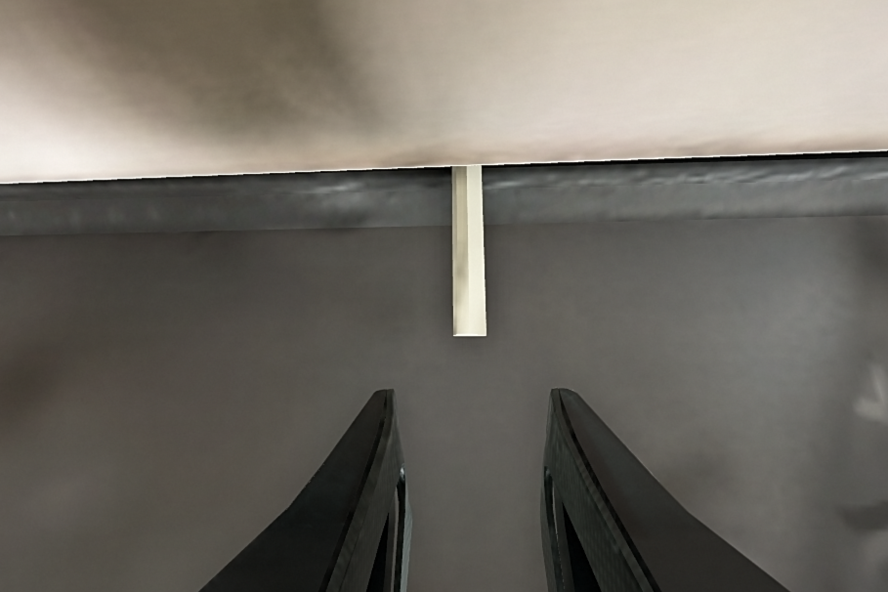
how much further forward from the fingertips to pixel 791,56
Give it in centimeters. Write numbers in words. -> Five centimetres
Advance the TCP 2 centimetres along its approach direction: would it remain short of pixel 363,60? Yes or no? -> Yes
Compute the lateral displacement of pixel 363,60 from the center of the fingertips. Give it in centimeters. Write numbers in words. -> Two centimetres to the left
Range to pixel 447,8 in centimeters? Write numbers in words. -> Ten centimetres
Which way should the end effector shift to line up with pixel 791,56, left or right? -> Right
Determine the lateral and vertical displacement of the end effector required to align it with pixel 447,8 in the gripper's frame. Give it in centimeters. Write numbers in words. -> Zero centimetres to the left / six centimetres up
